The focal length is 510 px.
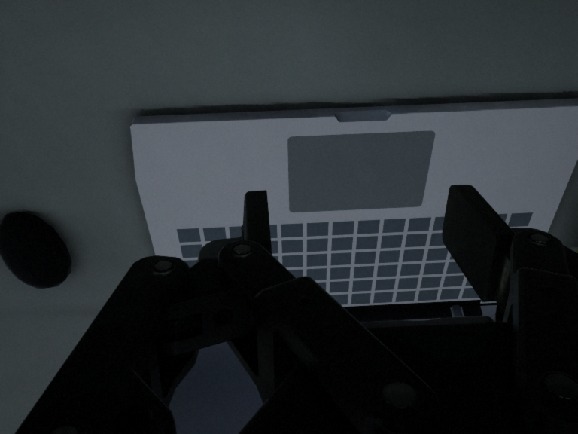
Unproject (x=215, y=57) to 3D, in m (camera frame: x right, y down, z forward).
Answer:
(-0.056, -0.122, 0.390)

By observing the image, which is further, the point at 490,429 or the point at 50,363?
the point at 50,363

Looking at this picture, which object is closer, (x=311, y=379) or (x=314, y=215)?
(x=311, y=379)

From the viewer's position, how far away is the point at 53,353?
61.3cm

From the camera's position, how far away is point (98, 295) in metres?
0.552

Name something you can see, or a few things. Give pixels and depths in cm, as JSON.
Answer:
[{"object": "mouse", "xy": [50, 267], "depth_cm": 48.6}]

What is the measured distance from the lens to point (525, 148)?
0.439 meters

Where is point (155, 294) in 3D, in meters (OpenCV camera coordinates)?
(-0.028, 0.016, 0.106)

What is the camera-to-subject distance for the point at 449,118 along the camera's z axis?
1.365ft

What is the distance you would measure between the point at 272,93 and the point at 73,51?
15.4cm

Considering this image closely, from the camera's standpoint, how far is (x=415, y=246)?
1.665ft

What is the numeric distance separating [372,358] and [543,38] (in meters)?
0.395

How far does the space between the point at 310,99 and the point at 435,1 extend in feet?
0.386

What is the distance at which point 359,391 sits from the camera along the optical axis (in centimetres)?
7.6

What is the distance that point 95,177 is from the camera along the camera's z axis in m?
0.454

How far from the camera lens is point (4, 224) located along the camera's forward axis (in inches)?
18.29

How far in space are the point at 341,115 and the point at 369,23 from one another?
0.073m
